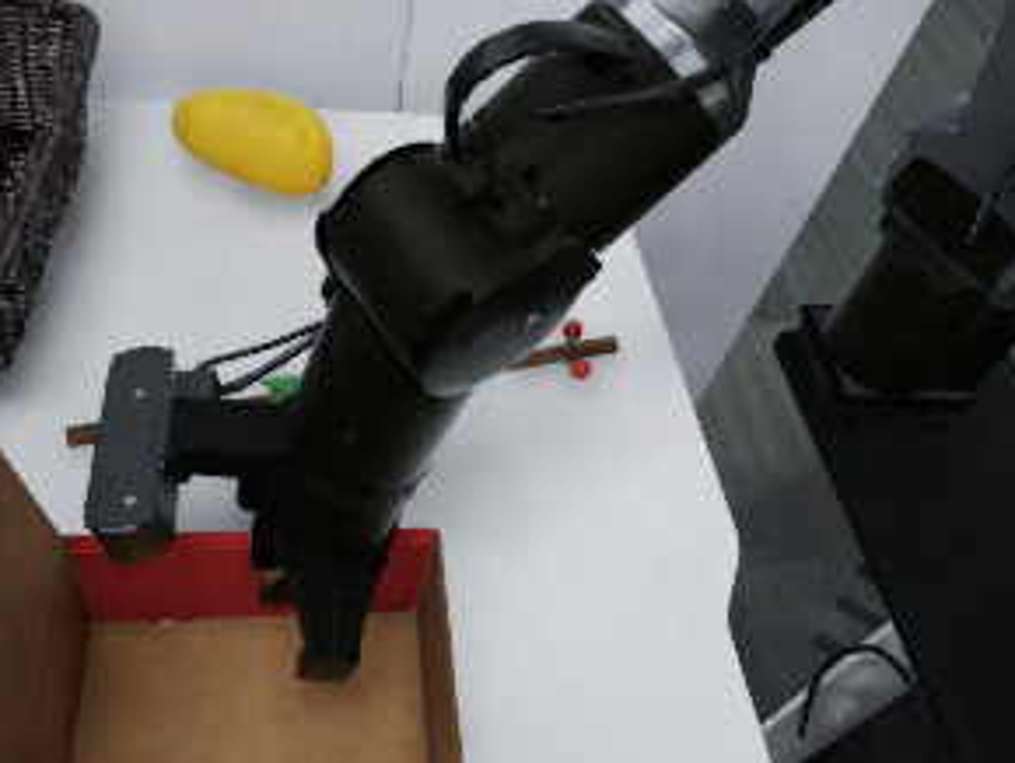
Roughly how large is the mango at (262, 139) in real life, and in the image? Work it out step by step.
Actual span ≈ 11.8 cm
Edge pixels: (171, 109), (331, 162)
Apparent span = √((331 − 171)² + (162 − 109)²) = 169 px
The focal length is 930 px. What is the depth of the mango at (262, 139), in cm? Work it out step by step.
Depth = focal length × actual span / apparent span = 930 × 11.8 / 169 = 64.9 cm
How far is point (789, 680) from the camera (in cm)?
128.8
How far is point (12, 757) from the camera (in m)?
0.323
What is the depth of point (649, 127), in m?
0.248
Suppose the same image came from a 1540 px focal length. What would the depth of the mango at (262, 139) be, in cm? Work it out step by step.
Depth = focal length × actual span / apparent span = 1540 × 11.8 / 169 = 107.5 cm
